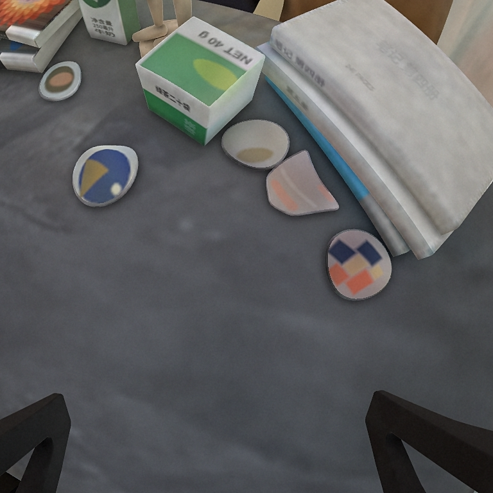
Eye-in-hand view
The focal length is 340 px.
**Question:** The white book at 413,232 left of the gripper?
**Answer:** No.

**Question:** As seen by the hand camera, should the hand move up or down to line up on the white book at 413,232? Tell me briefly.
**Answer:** Camera frame says up.

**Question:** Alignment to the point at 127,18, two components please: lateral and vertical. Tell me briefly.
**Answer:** I'd say 93 mm left and 235 mm up.

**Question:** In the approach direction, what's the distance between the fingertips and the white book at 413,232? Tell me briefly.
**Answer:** Estimated 167 mm.

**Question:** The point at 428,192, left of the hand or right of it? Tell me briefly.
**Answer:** Right, as far as I can tell.

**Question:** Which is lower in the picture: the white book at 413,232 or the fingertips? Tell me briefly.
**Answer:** In the picture, the fingertips appear lower than the white book at 413,232.

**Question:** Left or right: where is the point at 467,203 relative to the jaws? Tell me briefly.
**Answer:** Confirmed: right.

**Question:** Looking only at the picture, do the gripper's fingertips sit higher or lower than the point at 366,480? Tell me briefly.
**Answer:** In the picture, the gripper's fingertips appear higher than the point at 366,480.

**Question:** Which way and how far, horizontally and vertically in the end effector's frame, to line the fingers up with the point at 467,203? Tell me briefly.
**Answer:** Move the gripper 215 mm right and 49 mm up.

